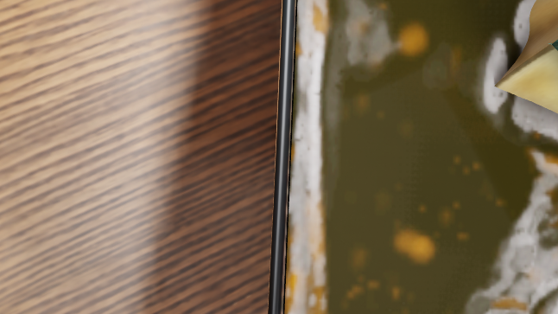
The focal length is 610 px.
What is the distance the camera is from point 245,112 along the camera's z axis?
0.629 ft

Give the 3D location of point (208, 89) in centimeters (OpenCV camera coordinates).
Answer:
(-2.2, -2.1, 19.0)

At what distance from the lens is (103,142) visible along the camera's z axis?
0.599 ft

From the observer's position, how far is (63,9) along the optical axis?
182 mm

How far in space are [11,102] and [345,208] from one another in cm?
11.3

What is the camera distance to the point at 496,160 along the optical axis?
0.123 m

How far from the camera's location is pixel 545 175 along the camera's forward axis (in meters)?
0.124

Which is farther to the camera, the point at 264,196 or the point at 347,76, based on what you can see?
the point at 264,196

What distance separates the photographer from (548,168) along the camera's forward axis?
125 mm

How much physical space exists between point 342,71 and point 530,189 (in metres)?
0.045

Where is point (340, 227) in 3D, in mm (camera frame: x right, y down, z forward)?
(12, 14, 117)

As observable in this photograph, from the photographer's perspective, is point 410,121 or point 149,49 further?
point 149,49

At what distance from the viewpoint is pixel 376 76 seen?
0.121 metres

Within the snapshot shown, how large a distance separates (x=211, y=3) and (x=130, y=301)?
3.74 inches

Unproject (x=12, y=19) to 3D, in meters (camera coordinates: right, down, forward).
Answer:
(-0.079, -0.041, 0.179)

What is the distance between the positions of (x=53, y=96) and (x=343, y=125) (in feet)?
0.333

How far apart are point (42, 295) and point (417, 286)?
114mm

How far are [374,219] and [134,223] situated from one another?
3.56 inches

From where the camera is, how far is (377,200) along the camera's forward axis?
0.388ft

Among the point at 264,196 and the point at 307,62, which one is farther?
the point at 264,196

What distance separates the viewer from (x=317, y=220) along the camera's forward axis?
116 mm
